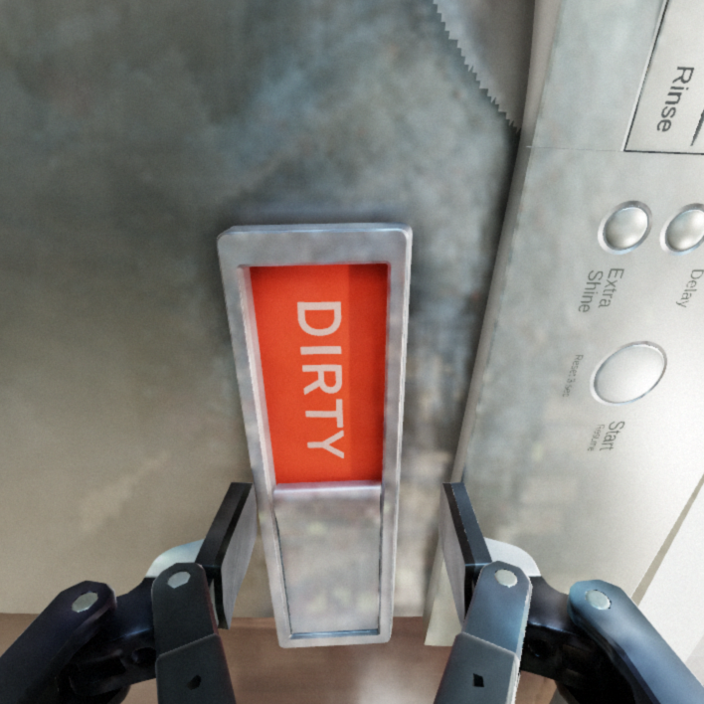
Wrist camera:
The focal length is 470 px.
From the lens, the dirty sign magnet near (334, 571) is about 177 mm away.
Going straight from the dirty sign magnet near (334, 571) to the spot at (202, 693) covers 101 mm.
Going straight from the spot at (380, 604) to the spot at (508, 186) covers 160 mm.
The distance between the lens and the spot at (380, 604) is 186 mm.
